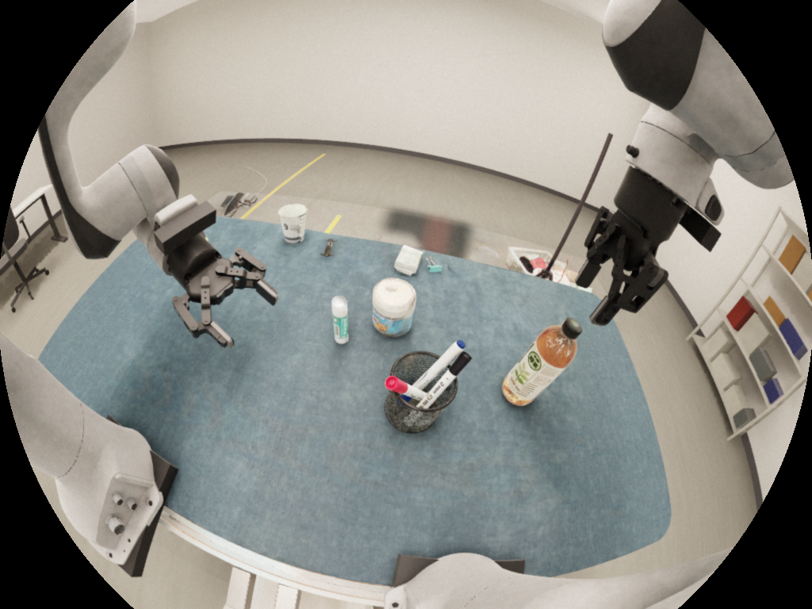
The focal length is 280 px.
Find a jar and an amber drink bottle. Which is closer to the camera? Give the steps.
Jar: at (395, 330), depth ≈ 49.8 cm
Amber drink bottle: at (548, 363), depth ≈ 35.4 cm
Depths: 35.4 < 49.8
Answer: amber drink bottle
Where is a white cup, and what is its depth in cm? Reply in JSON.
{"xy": [295, 225], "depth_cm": 62.6}
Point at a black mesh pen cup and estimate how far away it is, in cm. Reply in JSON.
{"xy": [429, 420], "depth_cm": 35.7}
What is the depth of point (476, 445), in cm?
38.7
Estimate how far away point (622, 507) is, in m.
0.30
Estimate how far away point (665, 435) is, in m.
1.16
